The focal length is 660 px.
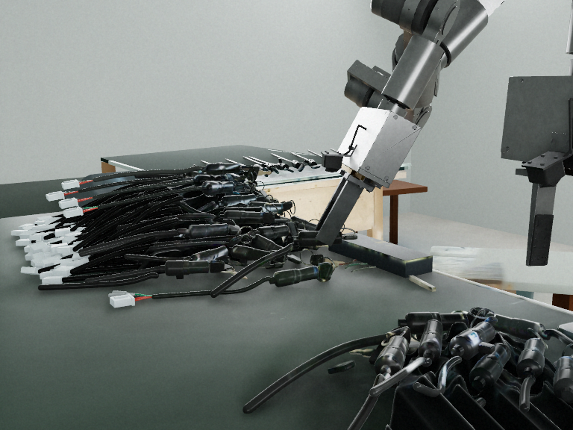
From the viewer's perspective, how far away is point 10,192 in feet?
5.51

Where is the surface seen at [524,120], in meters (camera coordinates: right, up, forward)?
(0.234, 0.093, 0.649)

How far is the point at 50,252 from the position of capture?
974 mm

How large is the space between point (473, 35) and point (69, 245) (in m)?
0.80

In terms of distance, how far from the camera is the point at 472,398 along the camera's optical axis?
0.50m

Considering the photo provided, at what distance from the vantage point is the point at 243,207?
103.8 centimetres

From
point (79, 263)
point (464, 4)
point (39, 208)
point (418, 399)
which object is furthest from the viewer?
point (39, 208)

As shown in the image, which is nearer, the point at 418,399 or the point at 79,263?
the point at 418,399

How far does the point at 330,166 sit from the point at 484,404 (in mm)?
418

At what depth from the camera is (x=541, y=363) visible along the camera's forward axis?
21.68 inches

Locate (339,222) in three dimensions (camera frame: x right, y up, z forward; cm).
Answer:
(6.9, -1.0, 86.6)

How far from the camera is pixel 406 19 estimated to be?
84.2 cm

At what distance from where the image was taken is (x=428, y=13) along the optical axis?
2.729 feet

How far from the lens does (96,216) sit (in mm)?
1147

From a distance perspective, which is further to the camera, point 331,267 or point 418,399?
point 331,267

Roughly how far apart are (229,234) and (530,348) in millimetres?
533

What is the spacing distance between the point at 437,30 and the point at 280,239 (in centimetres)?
38.0
